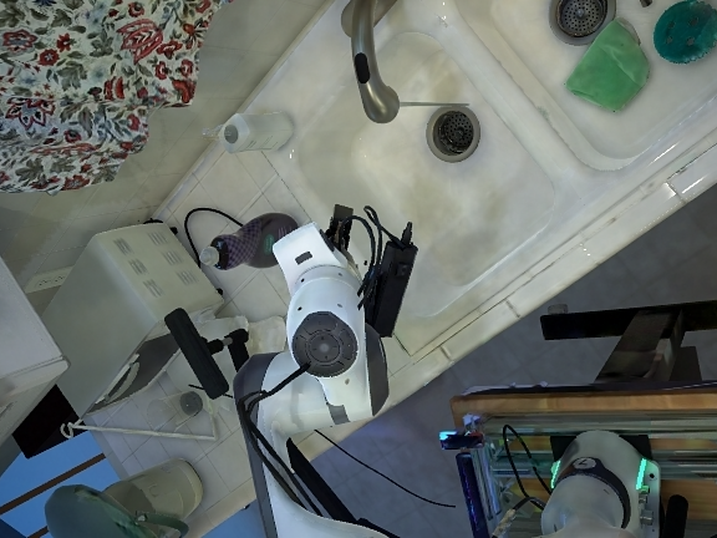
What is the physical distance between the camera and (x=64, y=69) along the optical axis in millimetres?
806

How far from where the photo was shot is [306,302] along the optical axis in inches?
28.43

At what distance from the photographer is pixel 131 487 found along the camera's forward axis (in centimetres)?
165.5

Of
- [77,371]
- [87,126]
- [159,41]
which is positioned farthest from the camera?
[77,371]

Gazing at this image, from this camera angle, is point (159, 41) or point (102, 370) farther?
point (102, 370)

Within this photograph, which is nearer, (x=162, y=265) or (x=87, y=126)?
(x=87, y=126)

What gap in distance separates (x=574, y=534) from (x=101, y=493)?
1011 millimetres

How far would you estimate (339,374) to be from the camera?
2.330 feet

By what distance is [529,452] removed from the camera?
1.24 meters

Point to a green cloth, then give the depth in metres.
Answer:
(613, 72), 1.146 metres

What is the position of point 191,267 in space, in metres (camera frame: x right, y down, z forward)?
(-0.351, -0.004, 1.413)

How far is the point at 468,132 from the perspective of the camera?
1.35m

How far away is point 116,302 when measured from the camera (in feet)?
4.29

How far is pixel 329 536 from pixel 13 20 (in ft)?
2.07

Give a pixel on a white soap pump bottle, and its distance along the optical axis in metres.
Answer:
(244, 130), 1.158 metres

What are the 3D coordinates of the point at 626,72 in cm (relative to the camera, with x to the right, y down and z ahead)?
(46.0, -33.6, 113.6)

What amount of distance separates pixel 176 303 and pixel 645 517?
926 mm

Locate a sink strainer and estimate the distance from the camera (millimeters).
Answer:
(600, 8), 1163 millimeters

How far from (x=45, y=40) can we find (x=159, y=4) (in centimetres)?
15.6

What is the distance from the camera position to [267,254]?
1.23 metres
